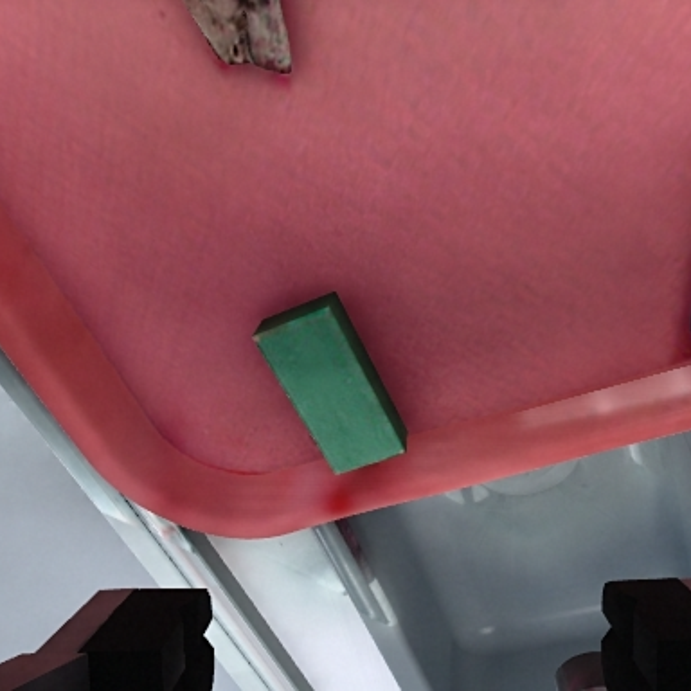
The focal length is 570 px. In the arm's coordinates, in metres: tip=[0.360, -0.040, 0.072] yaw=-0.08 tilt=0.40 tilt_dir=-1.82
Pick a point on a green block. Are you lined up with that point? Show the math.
Green block: pixel (317, 373)
Spot straight below the gripper: (423, 304)
Error right in the image ≈ -0.036 m
Error up in the image ≈ -0.020 m
Image right, in the arm's axes = (cos(yaw), sin(yaw)) = (cos(-0.08), sin(-0.08)) = (0.997, -0.080)
Image up, in the arm's axes = (-sin(yaw), cos(yaw)) = (0.080, 0.997)
Move = error right × image right + error up × image up = -0.036 × (0.997, -0.080) + (-0.020) × (0.080, 0.997) = (-0.037, -0.017) m
New position = tip + move = (0.360, -0.040) + (-0.037, -0.017) = (0.323, -0.057) m
Distance to move = √((-0.037)² + (-0.017)²) = 0.041 m
Lined up (within 0.02 m)? 0.041 ≥ 0.02, so no
